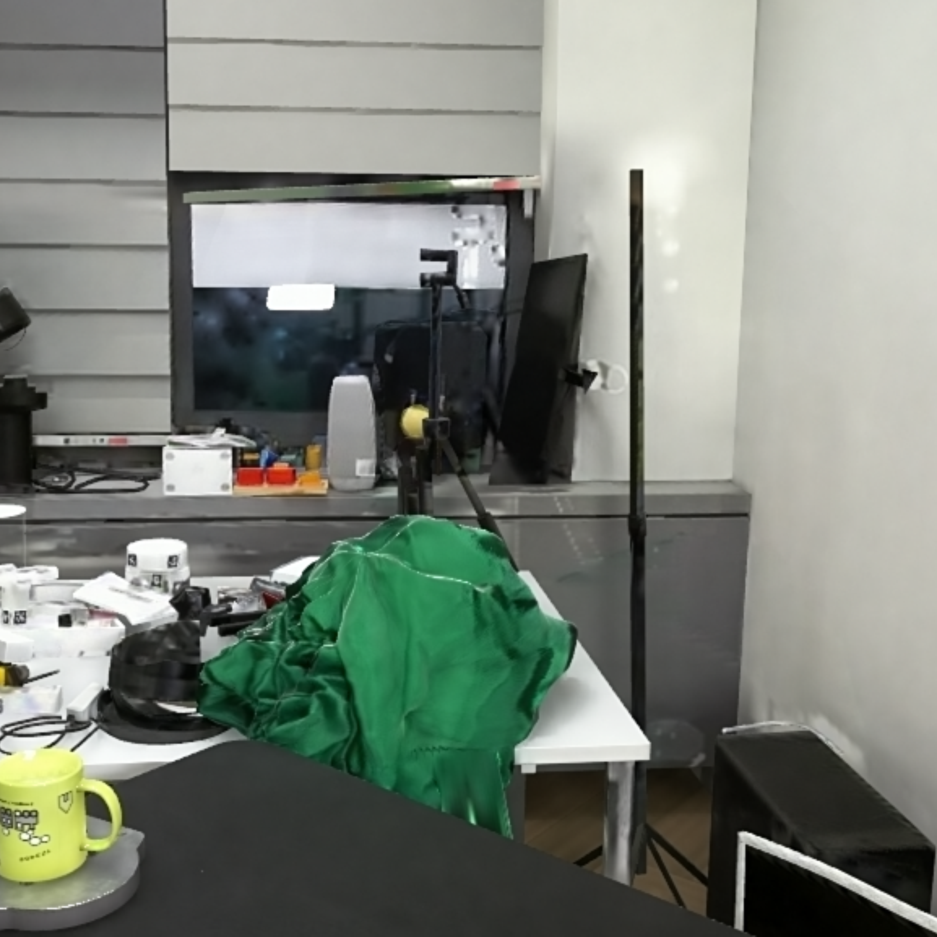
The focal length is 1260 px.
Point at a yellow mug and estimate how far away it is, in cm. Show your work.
Location: (33, 781)
Edges: (54, 748), (59, 876)
Size in pixels = √((59 - 54)² + (876 - 748)²) = 128 px
Actual size ≈ 12.0 cm
Distance from the camera = focal length · actual size / size in pixels = 1260 · 12.0 / 128 = 118.1 cm
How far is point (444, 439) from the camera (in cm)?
230.3
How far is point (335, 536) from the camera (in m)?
2.76
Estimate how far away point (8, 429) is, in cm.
266.5
